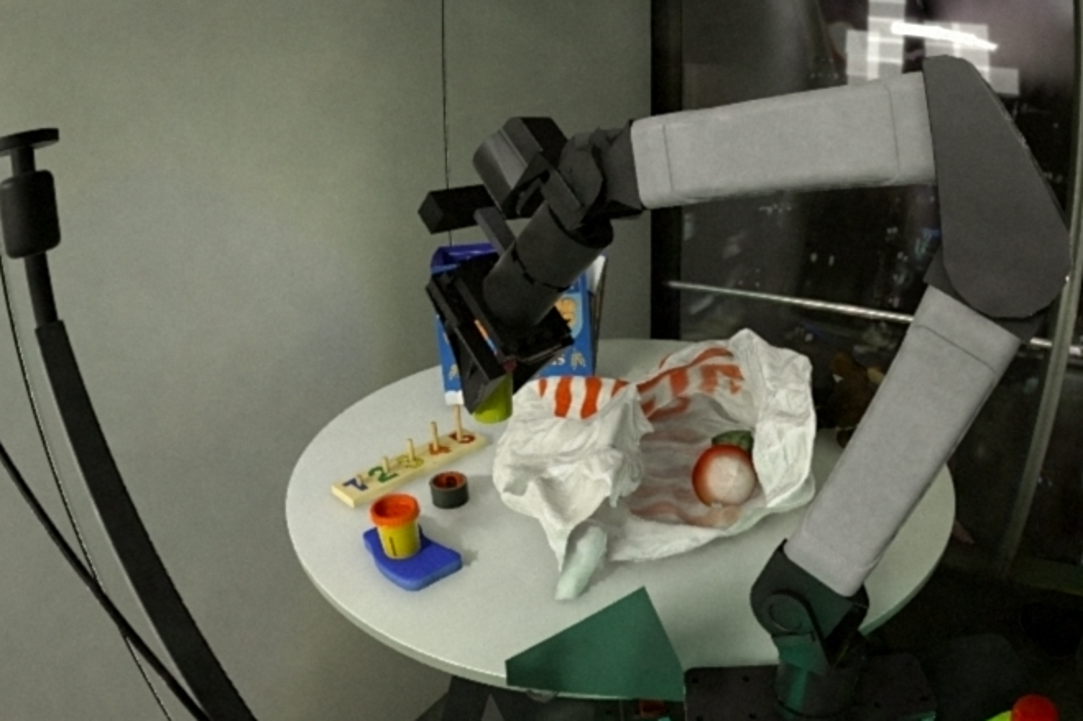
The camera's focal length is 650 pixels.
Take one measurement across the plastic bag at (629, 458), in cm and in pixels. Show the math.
True size ≈ 32.5 cm
Edge pixels: (509, 507), (811, 387)
Apparent size = √((811 − 509)² + (507 − 387)²) = 325 px
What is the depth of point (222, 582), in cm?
105.2
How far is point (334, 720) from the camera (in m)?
1.340
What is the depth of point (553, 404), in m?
0.885
